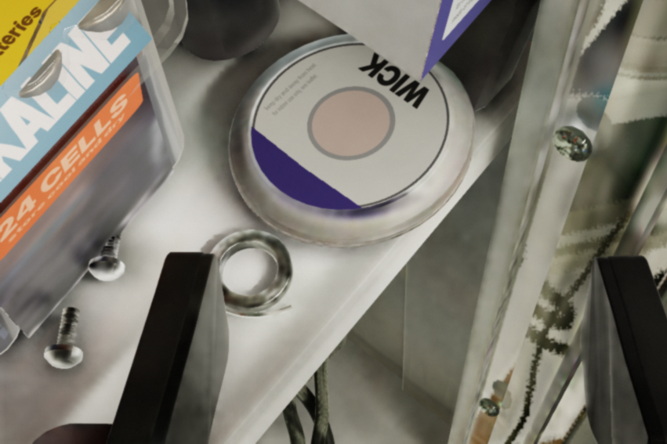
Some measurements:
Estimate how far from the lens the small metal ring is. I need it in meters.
around 0.18 metres
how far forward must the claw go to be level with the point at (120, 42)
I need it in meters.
around 0.02 metres
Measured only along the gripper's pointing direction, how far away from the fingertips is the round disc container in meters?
around 0.03 metres
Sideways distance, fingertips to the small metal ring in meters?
0.03 metres left
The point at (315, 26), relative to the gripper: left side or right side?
left
